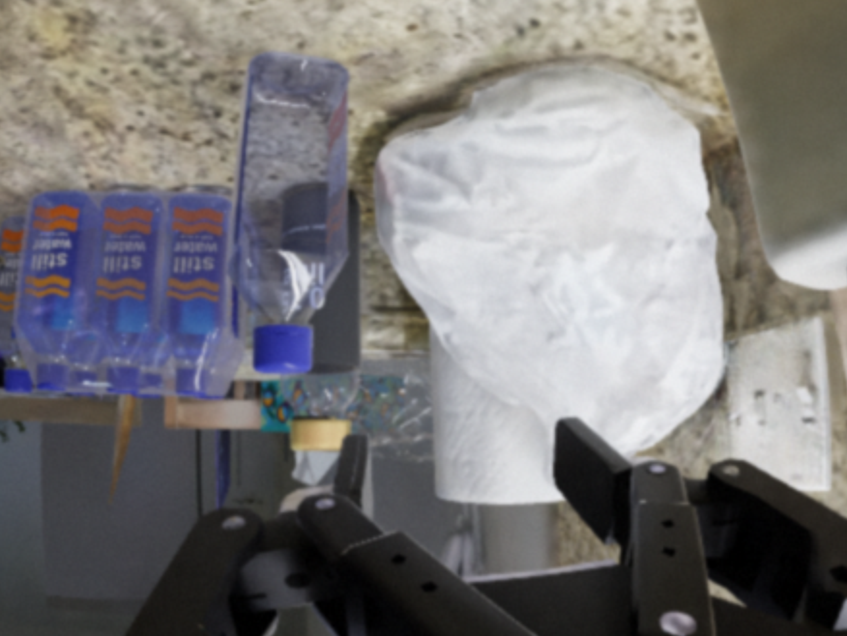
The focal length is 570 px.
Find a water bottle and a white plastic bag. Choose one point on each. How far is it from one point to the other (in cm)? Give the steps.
Water bottle: pixel (294, 277), depth ~ 28.1 cm
White plastic bag: pixel (548, 242), depth ~ 30.9 cm
Offset in the image plane ~ 13.9 cm
Depth offset = 30.9 - 28.1 = 2.8 cm
Total distance = sqrt(offset in the image plane**2 + depth offset**2) = sqrt(13.9**2 + 2.8**2) = 14.2 cm
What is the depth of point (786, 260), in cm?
12.0
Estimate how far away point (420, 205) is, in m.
0.351
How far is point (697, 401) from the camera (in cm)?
37.4
